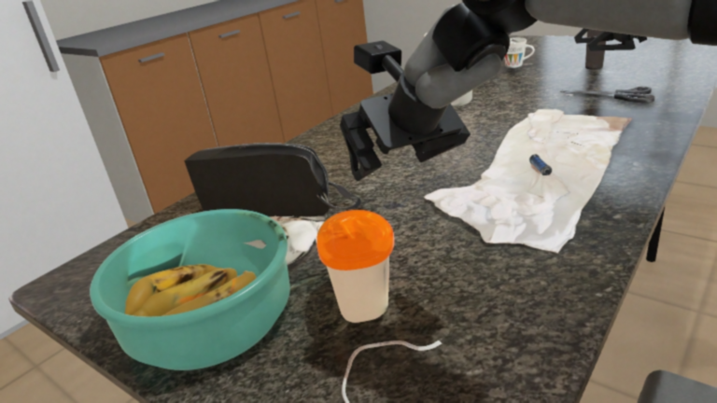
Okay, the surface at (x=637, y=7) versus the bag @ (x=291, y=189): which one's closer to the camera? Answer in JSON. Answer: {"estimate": "surface at (x=637, y=7)"}
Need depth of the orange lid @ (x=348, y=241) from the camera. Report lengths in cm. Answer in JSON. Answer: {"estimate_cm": 68.2}
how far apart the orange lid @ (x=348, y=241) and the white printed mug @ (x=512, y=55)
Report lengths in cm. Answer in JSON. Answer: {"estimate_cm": 113.8}
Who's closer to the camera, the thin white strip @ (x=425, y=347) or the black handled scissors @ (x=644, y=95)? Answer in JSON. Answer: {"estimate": "thin white strip"}
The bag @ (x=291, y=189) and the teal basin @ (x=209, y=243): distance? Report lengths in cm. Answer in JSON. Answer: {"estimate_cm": 16.8}
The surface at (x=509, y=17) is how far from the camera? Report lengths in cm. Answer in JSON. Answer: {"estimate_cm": 44.3}
